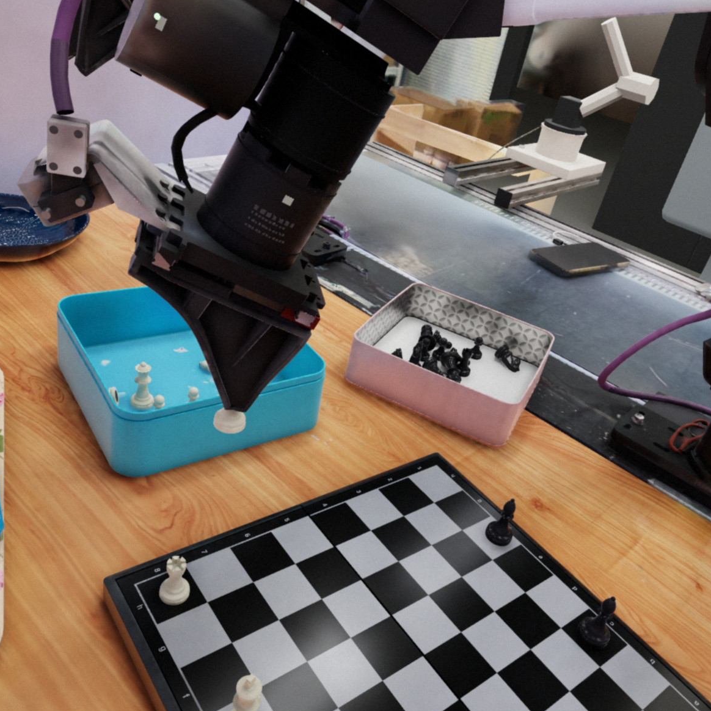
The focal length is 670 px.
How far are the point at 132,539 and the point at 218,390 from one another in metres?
0.141

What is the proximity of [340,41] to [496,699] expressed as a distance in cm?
36.6

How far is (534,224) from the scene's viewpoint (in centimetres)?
118.9

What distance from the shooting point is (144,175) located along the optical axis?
34.3cm

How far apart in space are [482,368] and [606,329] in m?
0.244

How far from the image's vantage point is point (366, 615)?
42.5 centimetres

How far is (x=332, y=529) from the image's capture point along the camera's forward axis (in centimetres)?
48.1

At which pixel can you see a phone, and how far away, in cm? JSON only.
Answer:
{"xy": [590, 259], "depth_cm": 105.1}

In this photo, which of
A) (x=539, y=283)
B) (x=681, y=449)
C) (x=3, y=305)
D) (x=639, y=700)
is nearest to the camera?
(x=639, y=700)

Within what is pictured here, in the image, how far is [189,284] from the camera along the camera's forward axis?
341 mm

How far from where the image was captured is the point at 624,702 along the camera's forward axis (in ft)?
1.337

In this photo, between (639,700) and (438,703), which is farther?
(639,700)

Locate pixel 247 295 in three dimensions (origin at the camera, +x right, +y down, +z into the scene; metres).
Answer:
(-0.056, -0.031, 0.350)

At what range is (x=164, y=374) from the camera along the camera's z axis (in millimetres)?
621

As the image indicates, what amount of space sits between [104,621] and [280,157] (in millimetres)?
293

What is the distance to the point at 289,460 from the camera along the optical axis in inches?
22.05

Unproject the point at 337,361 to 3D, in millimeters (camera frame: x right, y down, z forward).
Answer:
(-19, 7, 701)

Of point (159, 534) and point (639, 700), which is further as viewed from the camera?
point (159, 534)

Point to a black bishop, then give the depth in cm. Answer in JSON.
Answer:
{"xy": [499, 529], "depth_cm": 49.6}
